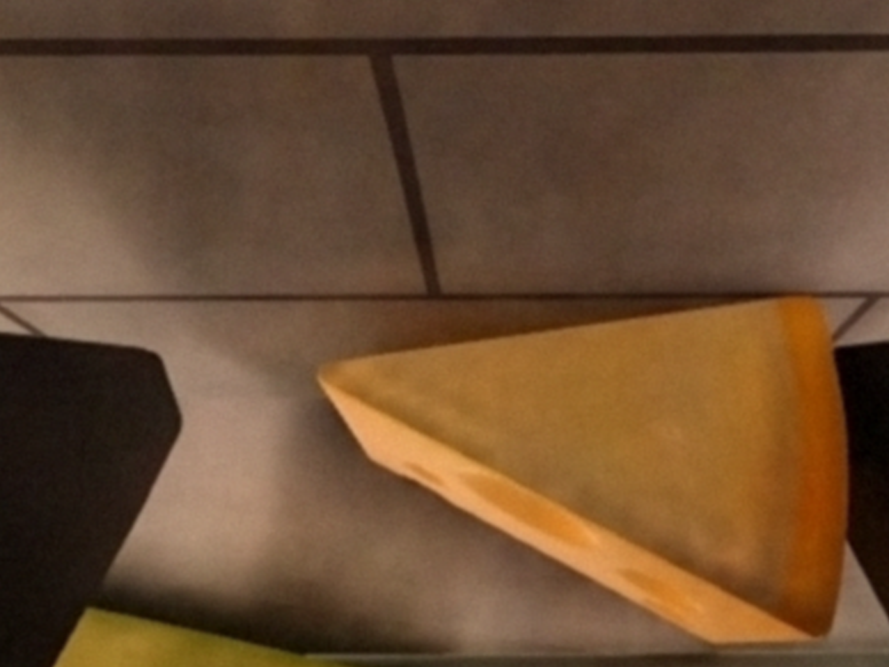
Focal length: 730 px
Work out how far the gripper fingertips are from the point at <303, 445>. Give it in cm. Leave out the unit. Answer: 3.9
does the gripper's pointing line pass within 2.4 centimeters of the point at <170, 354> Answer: no
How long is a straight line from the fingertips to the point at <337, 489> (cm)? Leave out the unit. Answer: 3.5
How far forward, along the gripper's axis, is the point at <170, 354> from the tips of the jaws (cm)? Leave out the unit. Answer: 1.0
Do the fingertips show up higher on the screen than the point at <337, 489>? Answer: yes
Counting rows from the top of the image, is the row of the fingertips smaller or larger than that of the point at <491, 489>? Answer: smaller
